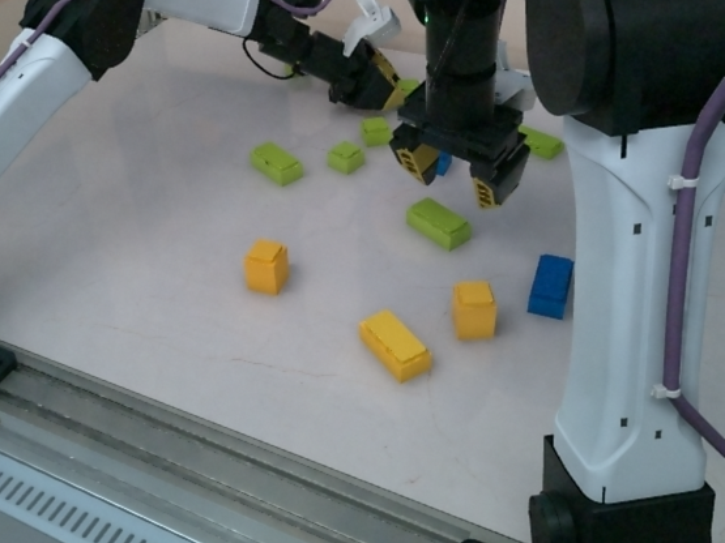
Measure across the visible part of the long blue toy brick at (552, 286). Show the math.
Real span ≈ 3.3 cm
Edges: (533, 282), (569, 290)
Span in pixels = √((569 − 533)² + (290 − 282)²) = 37 px
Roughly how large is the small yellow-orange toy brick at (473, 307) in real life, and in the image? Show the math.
Real span ≈ 5.1 cm
Edges: (472, 282), (475, 339)
Span in pixels = √((475 − 472)² + (339 − 282)²) = 57 px
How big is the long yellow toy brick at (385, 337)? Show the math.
Real span ≈ 6.6 cm
Edges: (367, 318), (420, 373)
Span in pixels = √((420 − 367)² + (373 − 318)²) = 76 px
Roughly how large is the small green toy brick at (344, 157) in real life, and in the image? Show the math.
Real span ≈ 4.2 cm
Edges: (330, 150), (361, 165)
Span in pixels = √((361 − 330)² + (165 − 150)²) = 34 px
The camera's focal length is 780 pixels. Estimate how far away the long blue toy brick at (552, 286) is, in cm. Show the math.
Distance from the camera = focal length × real span ÷ span in pixels = 780 × 3.3 ÷ 37 = 69.6 cm
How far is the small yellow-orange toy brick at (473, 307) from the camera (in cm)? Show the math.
Distance from the camera = focal length × real span ÷ span in pixels = 780 × 5.1 ÷ 57 = 69.8 cm
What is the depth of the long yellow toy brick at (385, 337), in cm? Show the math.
Distance from the camera = focal length × real span ÷ span in pixels = 780 × 6.6 ÷ 76 = 67.7 cm
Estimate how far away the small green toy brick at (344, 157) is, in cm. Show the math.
Distance from the camera = focal length × real span ÷ span in pixels = 780 × 4.2 ÷ 34 = 96.4 cm
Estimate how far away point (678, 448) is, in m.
0.384
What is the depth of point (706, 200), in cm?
34.2
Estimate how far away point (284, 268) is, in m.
0.757
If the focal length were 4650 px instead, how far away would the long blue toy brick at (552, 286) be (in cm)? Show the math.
Distance from the camera = focal length × real span ÷ span in pixels = 4650 × 3.3 ÷ 37 = 414.7 cm
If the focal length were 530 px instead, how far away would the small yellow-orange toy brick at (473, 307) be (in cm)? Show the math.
Distance from the camera = focal length × real span ÷ span in pixels = 530 × 5.1 ÷ 57 = 47.4 cm
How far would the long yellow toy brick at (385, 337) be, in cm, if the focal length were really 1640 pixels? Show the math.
Distance from the camera = focal length × real span ÷ span in pixels = 1640 × 6.6 ÷ 76 = 142.4 cm
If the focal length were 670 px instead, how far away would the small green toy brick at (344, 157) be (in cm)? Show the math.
Distance from the camera = focal length × real span ÷ span in pixels = 670 × 4.2 ÷ 34 = 82.8 cm
